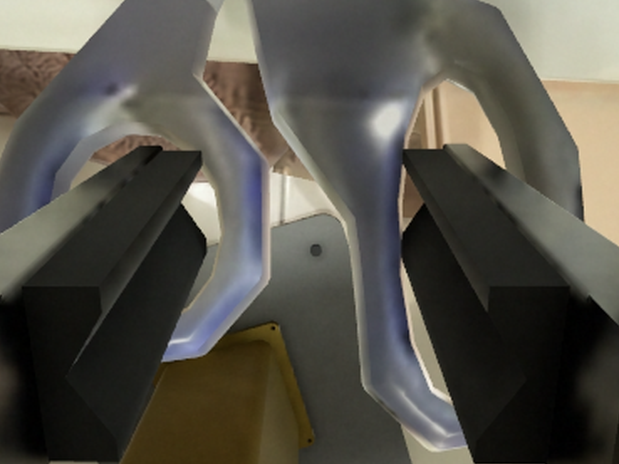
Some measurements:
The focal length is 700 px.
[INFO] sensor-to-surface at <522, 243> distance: 7.8 cm.
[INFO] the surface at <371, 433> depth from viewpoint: 101.6 cm.
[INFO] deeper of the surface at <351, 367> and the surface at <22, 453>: The surface at <351, 367>.
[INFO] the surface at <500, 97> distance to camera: 13.5 cm.
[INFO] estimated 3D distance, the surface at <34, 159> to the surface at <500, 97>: 8.9 cm.
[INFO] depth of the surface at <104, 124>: 13.3 cm.
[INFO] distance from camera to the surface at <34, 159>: 13.1 cm.
